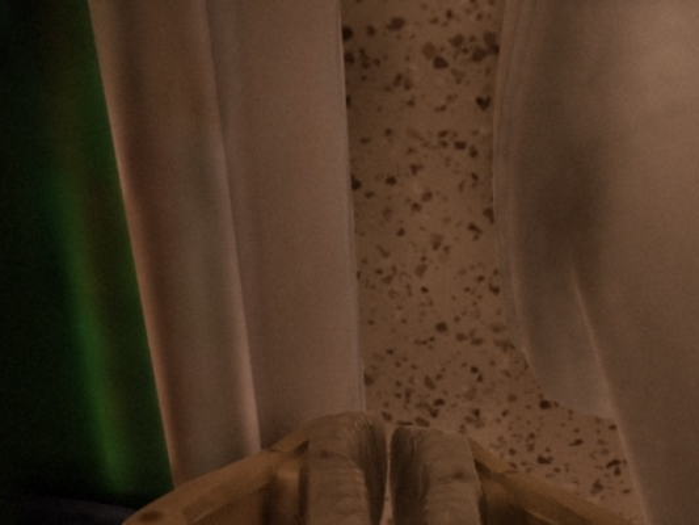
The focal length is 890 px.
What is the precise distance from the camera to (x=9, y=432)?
1.053ft

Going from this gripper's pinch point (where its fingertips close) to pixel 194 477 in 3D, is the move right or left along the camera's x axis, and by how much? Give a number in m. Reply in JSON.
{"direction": "left", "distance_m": 0.038}

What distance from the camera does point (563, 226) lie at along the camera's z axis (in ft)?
2.02

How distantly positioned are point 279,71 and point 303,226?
0.04m

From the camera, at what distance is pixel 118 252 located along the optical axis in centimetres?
28.6

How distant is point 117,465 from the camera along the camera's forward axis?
321 millimetres

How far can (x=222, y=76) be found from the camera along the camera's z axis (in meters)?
0.14

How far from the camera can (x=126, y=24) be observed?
135mm

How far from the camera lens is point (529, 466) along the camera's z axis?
42.12 inches

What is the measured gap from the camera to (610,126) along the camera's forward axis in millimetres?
582

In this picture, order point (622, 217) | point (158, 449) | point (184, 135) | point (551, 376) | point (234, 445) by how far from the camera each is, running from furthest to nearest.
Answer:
point (551, 376) → point (622, 217) → point (158, 449) → point (234, 445) → point (184, 135)

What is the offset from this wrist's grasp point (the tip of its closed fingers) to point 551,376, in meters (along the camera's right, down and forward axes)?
(0.155, 0.046, 0.511)

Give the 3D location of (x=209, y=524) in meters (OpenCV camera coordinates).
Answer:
(-0.022, 0.041, 0.139)

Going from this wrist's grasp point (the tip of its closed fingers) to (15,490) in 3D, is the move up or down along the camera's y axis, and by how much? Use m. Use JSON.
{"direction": "down", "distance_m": 0.038}

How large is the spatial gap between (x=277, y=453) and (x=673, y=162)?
1.358 feet

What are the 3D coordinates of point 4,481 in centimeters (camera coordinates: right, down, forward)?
(-12.7, 8.1, 33.1)

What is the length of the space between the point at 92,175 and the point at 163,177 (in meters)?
0.14

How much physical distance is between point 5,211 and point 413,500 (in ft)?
0.58

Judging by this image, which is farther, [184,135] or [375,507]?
[375,507]

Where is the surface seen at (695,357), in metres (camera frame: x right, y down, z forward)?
(0.143, 0.039, 0.363)

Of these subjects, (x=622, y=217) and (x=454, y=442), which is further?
(x=622, y=217)

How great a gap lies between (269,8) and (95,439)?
0.20 m

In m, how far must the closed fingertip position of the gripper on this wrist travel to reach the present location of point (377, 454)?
0.02

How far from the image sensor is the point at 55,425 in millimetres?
317

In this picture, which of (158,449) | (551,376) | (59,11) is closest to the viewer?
(59,11)

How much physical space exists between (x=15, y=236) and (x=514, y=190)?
1.573ft

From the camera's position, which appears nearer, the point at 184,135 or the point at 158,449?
the point at 184,135
